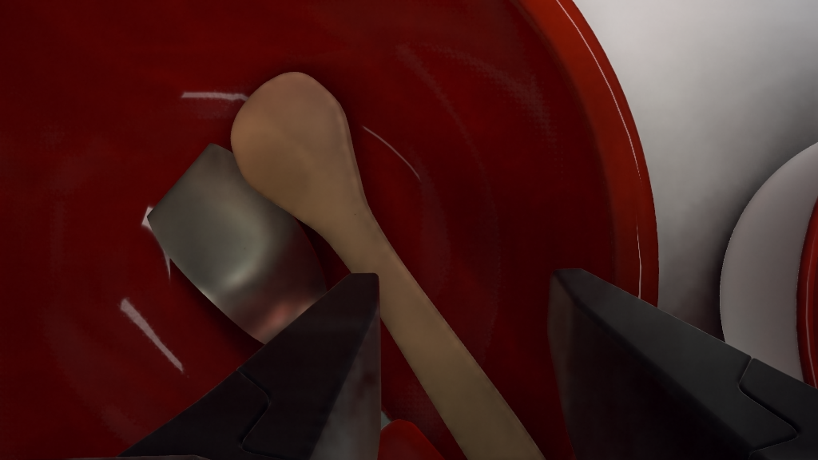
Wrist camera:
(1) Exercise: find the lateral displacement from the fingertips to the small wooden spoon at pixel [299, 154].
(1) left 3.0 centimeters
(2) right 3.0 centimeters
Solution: 1
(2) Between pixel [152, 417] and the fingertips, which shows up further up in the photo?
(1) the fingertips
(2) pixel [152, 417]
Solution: 1
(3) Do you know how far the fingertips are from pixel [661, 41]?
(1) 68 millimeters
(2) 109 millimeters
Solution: 2
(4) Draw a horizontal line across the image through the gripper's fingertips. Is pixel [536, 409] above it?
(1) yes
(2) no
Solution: 2
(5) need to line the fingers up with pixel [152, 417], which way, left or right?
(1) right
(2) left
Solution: 2
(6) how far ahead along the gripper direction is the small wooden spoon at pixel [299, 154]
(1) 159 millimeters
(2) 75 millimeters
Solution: 2
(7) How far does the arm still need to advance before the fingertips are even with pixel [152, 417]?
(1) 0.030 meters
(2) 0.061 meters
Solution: 2
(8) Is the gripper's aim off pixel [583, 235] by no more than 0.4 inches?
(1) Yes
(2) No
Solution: 2
